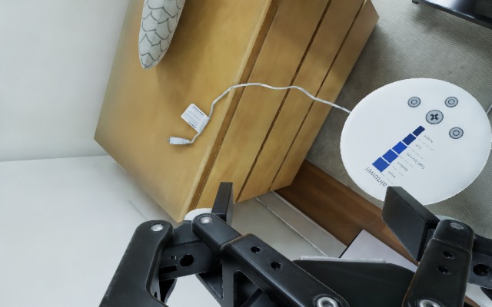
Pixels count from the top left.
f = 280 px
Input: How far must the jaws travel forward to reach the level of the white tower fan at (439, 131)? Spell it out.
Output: ten centimetres
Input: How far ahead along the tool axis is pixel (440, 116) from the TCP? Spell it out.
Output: ten centimetres
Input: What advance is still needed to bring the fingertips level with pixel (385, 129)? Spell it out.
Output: eleven centimetres
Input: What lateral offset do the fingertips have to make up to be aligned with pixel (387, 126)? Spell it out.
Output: right ten centimetres
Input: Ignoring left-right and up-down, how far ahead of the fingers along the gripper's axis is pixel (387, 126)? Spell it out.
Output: eleven centimetres
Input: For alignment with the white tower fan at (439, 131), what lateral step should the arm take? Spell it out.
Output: right fourteen centimetres
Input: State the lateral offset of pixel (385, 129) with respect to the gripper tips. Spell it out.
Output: right nine centimetres
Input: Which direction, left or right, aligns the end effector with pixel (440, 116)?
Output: right
